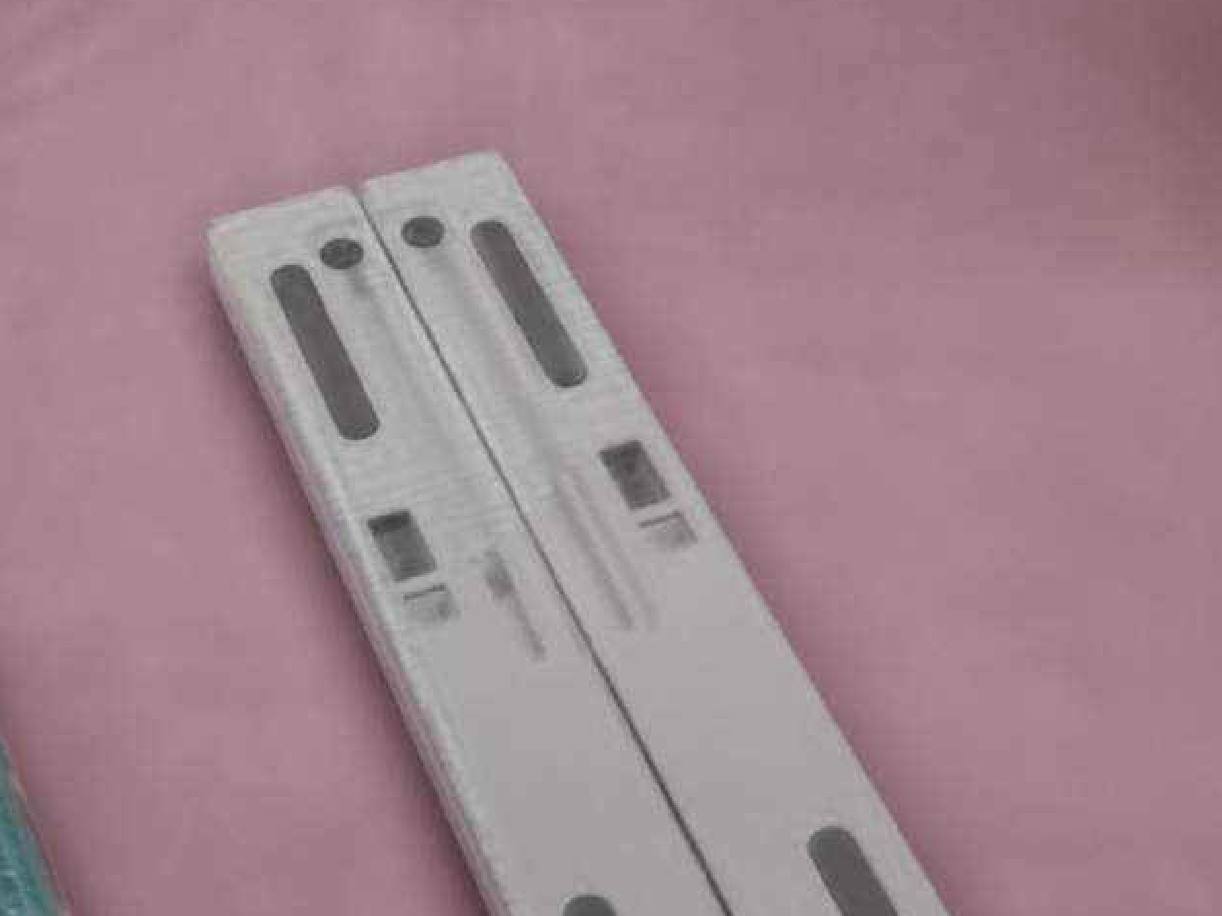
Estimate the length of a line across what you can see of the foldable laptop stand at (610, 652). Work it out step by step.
Actual span ≈ 6.2 cm
Endpoints: (413, 739), (757, 588)
Span in the image = √((757 − 413)² + (739 − 588)²) = 376 px
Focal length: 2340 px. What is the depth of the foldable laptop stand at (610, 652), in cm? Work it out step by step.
Distance from the camera = focal length × actual span / span in the image = 2340 × 6.2 / 376 = 38.6 cm
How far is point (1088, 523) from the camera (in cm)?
41.3
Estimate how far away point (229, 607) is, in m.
0.403
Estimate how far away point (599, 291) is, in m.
0.455
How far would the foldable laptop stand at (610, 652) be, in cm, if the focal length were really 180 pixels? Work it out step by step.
Distance from the camera = focal length × actual span / span in the image = 180 × 6.2 / 376 = 3.0 cm
